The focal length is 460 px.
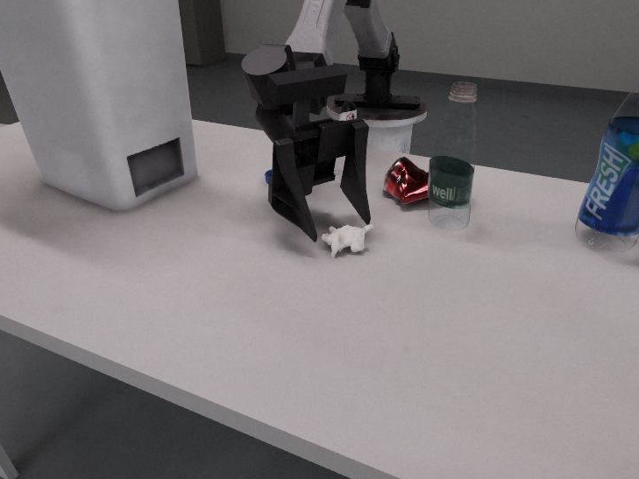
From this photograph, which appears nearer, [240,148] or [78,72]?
[78,72]

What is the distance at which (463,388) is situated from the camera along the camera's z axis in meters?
0.39

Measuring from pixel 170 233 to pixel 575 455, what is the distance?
0.49 metres

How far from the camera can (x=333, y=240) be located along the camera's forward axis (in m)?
0.56

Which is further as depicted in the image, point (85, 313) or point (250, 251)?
point (250, 251)

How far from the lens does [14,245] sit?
1.897ft

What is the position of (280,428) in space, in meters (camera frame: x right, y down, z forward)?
(-0.030, 0.146, 0.355)

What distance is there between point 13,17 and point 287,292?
0.47 m

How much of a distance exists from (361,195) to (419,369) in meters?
0.24

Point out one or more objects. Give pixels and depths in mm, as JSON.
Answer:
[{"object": "crushed red soda can", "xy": [408, 177], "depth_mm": 671}, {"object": "plastic bottle", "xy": [620, 186], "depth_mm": 522}, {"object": "crumpled white paper", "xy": [344, 238], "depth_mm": 560}]

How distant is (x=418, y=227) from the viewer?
24.32 inches

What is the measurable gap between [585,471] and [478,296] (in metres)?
0.20

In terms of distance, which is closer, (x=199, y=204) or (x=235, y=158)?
(x=199, y=204)

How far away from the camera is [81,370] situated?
138.3cm

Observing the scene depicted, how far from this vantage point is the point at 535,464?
1.080ft

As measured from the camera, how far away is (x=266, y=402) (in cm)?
37.6

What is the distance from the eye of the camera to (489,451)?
33.8cm

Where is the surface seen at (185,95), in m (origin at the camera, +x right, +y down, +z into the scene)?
(-0.195, -0.209, 0.677)
